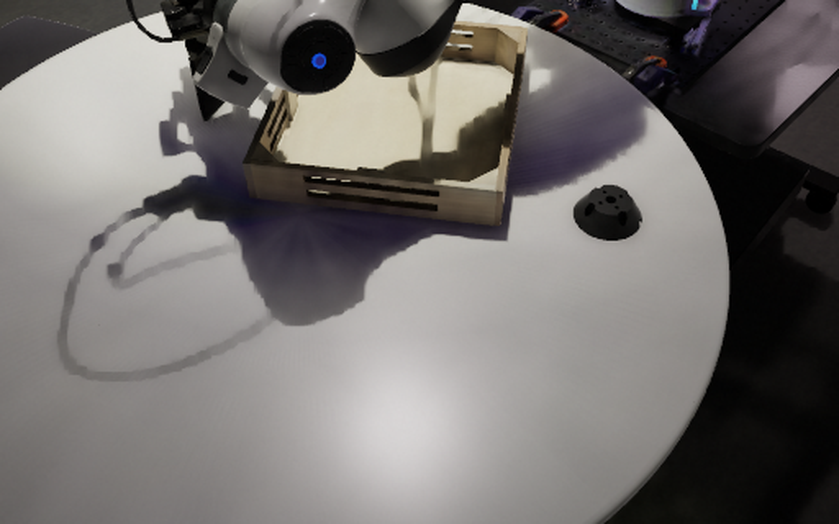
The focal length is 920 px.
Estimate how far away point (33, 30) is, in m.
1.733
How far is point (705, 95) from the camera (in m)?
1.358
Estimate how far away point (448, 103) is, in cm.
112.8
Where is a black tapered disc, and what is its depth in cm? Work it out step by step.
Position in the image: (595, 225)
Endpoints: (590, 191), (625, 238)
Size in pixels = sqrt((625 - 590)^2 + (238 - 191)^2) = 59 px
True size ≈ 6.3 cm
Depth = focal length * true size / size in pixels = 920 * 6.3 / 59 = 98.2 cm
